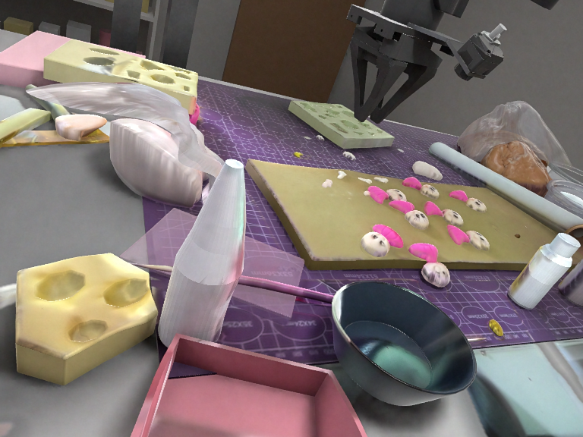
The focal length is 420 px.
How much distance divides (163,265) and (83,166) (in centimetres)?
12.7

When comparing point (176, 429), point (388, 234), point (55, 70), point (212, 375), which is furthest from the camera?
point (55, 70)

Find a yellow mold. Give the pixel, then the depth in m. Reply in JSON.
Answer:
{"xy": [92, 319], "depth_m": 0.184}

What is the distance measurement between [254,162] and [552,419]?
289 mm

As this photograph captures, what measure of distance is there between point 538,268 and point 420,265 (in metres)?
0.090

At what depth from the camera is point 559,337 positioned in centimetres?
32.5

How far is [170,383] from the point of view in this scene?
0.626 feet

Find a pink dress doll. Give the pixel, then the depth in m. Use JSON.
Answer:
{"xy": [440, 271], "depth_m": 0.327}

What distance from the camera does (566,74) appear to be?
1909mm

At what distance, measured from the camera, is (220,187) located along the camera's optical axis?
0.166 m

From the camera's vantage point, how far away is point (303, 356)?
0.745ft

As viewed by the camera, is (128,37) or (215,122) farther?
(128,37)

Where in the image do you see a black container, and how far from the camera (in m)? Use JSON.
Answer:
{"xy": [434, 355], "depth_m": 0.244}

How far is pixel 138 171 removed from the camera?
28.6cm

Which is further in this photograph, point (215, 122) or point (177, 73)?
point (215, 122)

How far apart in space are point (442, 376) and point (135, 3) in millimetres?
777

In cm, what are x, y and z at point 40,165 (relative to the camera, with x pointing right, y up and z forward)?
(-17.8, 3.8, 29.5)

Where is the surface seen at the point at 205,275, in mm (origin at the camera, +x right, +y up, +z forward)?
(-37, -24, 176)

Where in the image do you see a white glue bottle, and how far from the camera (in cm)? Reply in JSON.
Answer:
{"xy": [200, 300], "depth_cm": 18.2}

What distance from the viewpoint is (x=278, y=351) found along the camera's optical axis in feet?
0.736

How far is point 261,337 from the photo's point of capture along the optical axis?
9.00 inches
